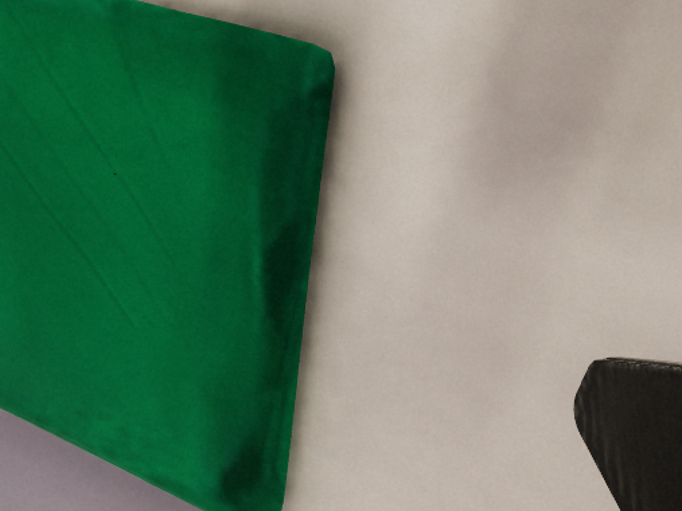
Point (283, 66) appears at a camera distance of 127mm.
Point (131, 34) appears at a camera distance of 132mm.
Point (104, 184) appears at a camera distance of 157mm.
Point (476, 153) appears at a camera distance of 133mm.
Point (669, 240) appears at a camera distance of 131mm.
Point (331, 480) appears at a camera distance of 204mm.
